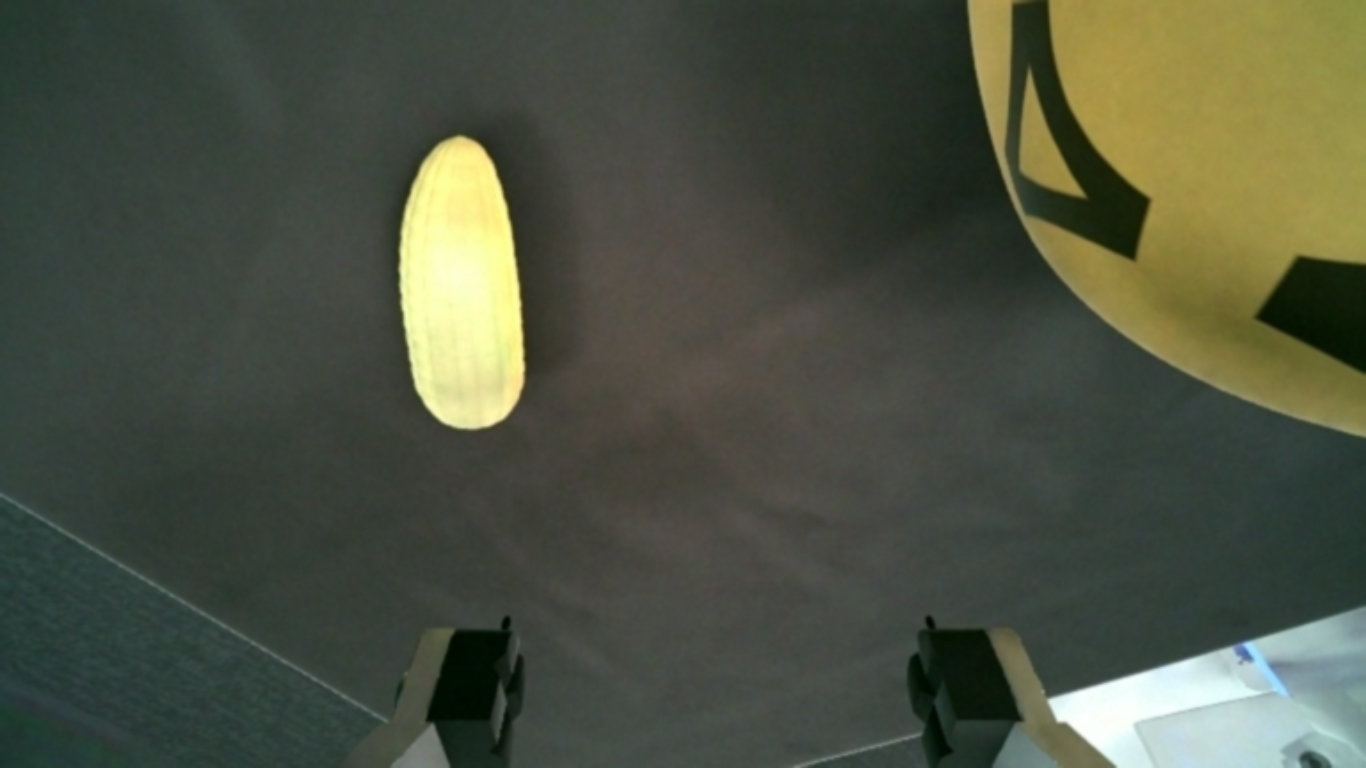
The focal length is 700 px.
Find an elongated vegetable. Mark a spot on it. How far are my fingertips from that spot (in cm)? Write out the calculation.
Where the fingertips would meet: at (717, 647), depth ≈ 12.0 cm
Elongated vegetable: at (468, 306), depth ≈ 18.5 cm
Ahead = object depth − fingertip depth = 18.5 − 12.0 = 6.5 cm
Right of the fingertips ≈ -6.3 cm
Down from the fingertips ≈ -6.6 cm
Straight-line distance = √(ahead² + right² + down²) = √(6.5² + (-6.3)² + (-6.6)²) = 11.2 cm
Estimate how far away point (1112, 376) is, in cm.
23.4
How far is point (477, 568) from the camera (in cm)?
29.4
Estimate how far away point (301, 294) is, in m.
0.218
